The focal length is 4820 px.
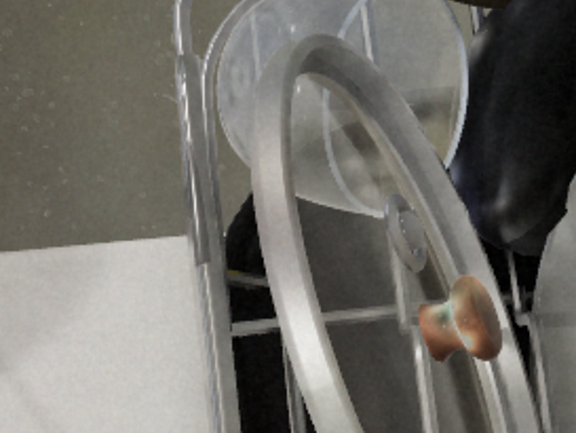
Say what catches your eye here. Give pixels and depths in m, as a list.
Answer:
- round lid [325, 182]: 1.167 m

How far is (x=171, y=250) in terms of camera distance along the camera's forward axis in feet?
4.415

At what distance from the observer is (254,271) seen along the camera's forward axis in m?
1.331

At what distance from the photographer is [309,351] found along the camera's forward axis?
111.6 centimetres

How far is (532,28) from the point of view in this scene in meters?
1.282

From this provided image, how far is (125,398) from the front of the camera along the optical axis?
1321 mm

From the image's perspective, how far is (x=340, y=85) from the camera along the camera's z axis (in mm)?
1218

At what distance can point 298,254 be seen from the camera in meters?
1.121

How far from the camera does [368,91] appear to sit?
1.233m
